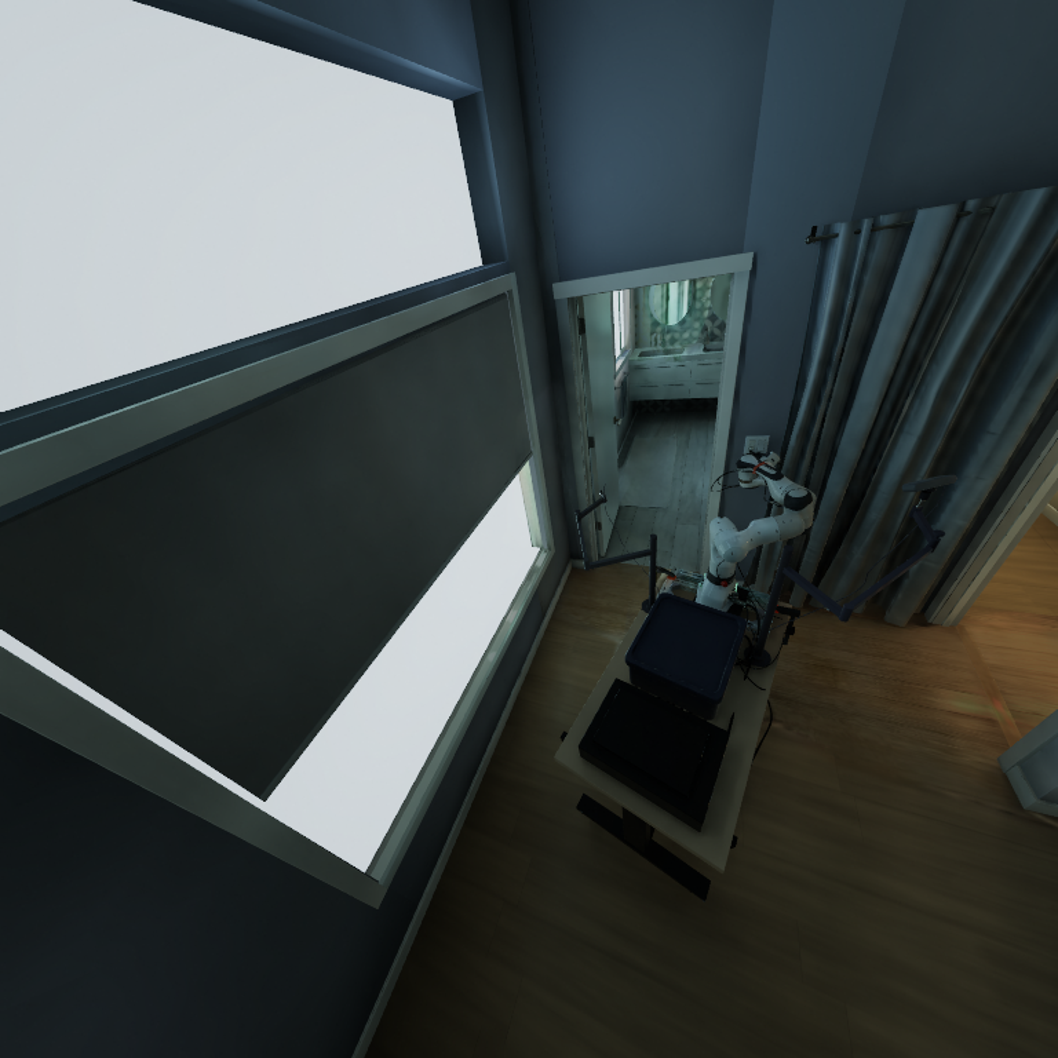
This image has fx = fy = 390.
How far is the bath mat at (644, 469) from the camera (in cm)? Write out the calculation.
Physical size ≈ 55.6 cm
Edge pixels: (624, 467), (673, 474)
Apparent size = sqrt((673 - 624)^2 + (474 - 467)^2) = 49 px
Depth = focal length * physical size / apparent size = 390 * 55.6 / 49 = 442.5 cm
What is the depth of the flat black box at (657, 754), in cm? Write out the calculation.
Physical size ≈ 33.5 cm
Edge pixels: (636, 793), (683, 709)
Apparent size = sqrt((683 - 636)^2 + (793 - 709)^2) = 96 px
Depth = focal length * physical size / apparent size = 390 * 33.5 / 96 = 136.1 cm
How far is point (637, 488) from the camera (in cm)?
414.9
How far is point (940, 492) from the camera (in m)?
2.015
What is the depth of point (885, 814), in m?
1.766
